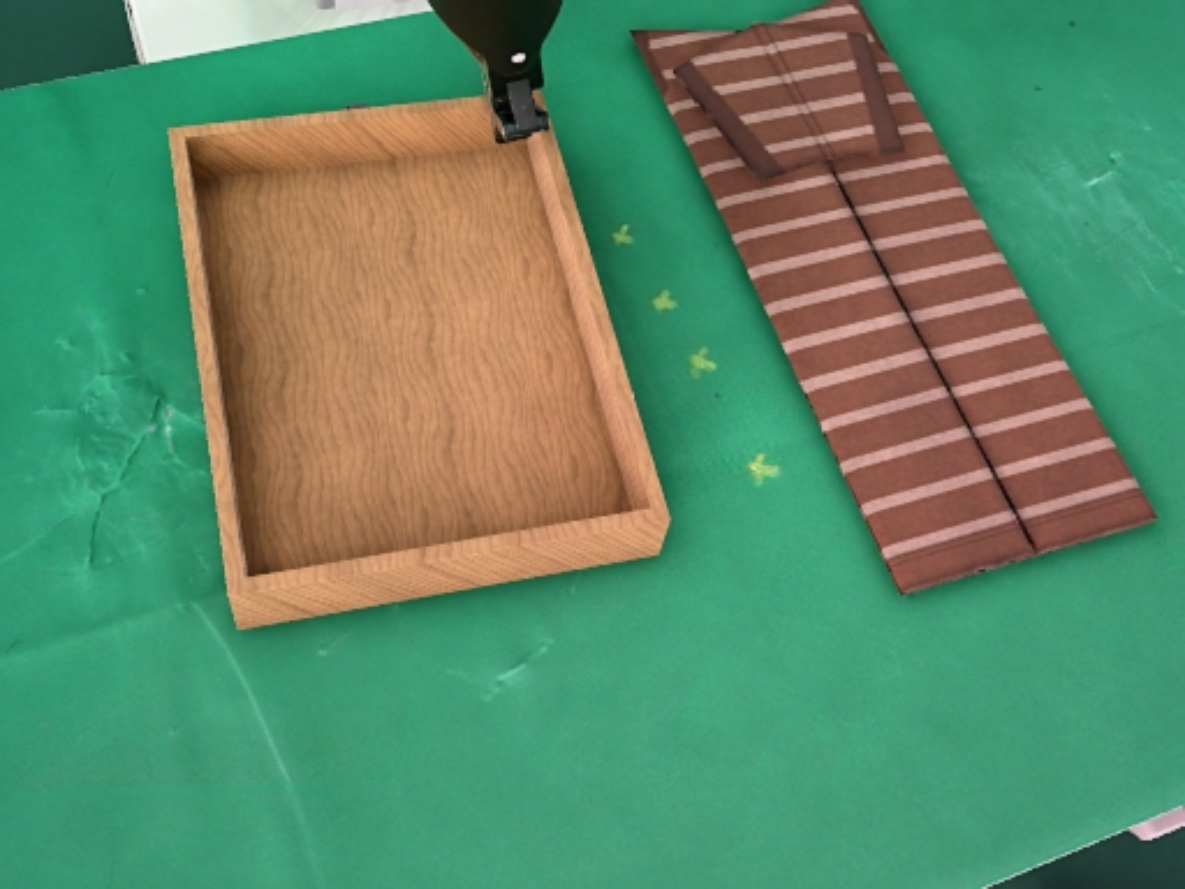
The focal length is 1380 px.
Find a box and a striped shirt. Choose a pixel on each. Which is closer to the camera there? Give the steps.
Box: pixel (339, 339), depth ≈ 73.5 cm
Striped shirt: pixel (815, 140), depth ≈ 83.3 cm
Depths: 73.5 < 83.3
Closer to the camera: box
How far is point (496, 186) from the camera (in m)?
0.80
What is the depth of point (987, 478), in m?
0.73
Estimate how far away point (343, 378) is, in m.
0.72
